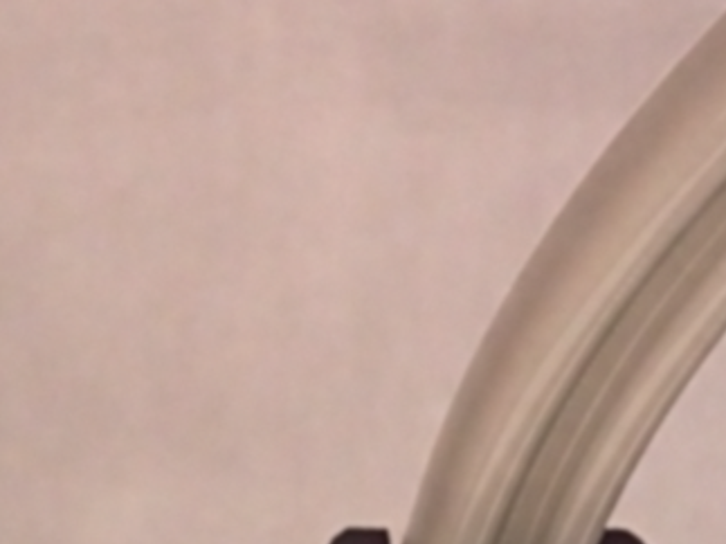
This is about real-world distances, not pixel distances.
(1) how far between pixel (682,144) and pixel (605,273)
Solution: around 8 mm
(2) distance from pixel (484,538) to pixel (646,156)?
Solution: around 24 mm
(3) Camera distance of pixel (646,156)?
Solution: around 95 mm
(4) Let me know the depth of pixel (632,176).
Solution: around 96 mm
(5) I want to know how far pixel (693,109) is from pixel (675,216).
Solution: around 5 mm
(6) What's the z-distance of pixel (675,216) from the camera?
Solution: around 96 mm
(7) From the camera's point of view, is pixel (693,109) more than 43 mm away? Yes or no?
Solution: yes
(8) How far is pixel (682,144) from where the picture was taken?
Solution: around 94 mm
